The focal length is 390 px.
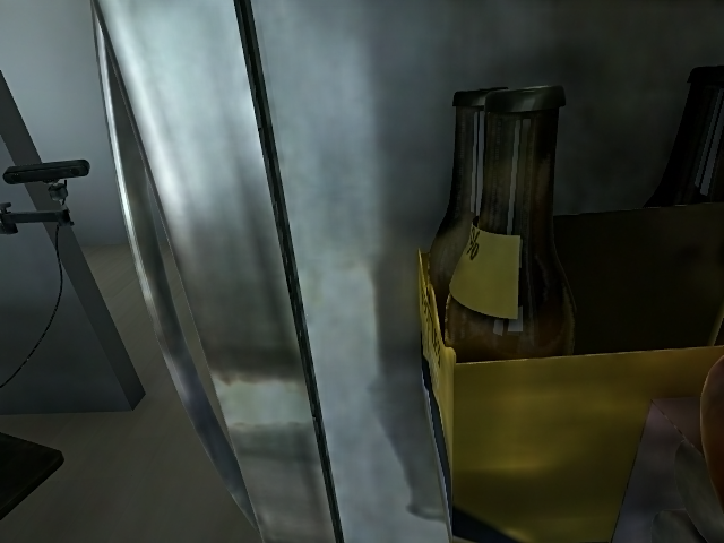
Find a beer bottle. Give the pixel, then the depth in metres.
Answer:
[499, 320], 0.161 metres

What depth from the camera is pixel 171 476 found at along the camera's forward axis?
1581 millimetres

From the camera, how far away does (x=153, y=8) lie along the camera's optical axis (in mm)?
250

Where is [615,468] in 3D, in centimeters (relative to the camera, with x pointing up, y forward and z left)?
(-9.4, 18.6, -12.1)

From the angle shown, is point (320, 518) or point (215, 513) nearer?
point (320, 518)

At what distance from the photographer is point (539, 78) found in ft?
0.742

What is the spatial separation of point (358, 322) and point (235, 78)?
0.637ft

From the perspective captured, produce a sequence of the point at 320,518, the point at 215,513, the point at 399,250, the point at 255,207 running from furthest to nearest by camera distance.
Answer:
the point at 215,513 → the point at 320,518 → the point at 255,207 → the point at 399,250

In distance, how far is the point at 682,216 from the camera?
196 millimetres

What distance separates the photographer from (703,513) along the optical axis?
0.530ft

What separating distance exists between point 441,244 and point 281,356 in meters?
0.207

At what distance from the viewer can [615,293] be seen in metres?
0.215

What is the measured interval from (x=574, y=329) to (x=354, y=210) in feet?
0.496

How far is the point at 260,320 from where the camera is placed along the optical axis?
348 millimetres

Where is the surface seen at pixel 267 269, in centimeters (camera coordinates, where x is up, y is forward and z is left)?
(0.1, 32.7, 7.9)

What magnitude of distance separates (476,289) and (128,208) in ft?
1.009

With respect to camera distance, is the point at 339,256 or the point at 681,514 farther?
the point at 339,256

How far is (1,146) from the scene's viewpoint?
1405 mm
